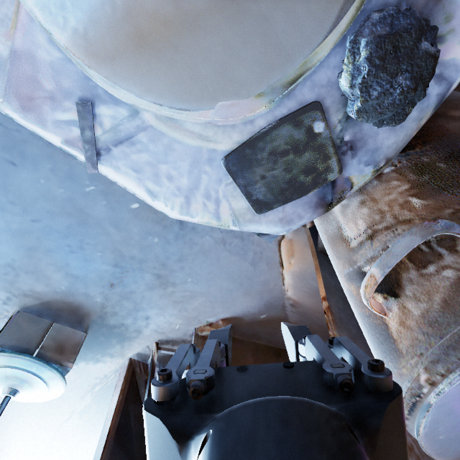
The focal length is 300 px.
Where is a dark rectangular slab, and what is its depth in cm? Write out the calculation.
Pixel: (284, 148)
Opposite edges: (236, 186), (332, 136)
Span in pixels = √((332 - 236)² + (186 - 136)²) = 108 px
Actual span ≈ 14.7 cm
Depth = focal length × actual span / span in pixels = 300 × 14.7 / 108 = 40.8 cm
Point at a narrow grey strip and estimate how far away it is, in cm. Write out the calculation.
Pixel: (90, 157)
Opposite edges: (83, 101), (93, 173)
Span in pixels = √((93 - 83)² + (173 - 101)²) = 73 px
Actual span ≈ 9.6 cm
Depth = focal length × actual span / span in pixels = 300 × 9.6 / 73 = 39.5 cm
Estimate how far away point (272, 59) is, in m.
0.339
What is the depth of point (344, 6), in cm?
31.2
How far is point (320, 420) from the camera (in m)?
0.074
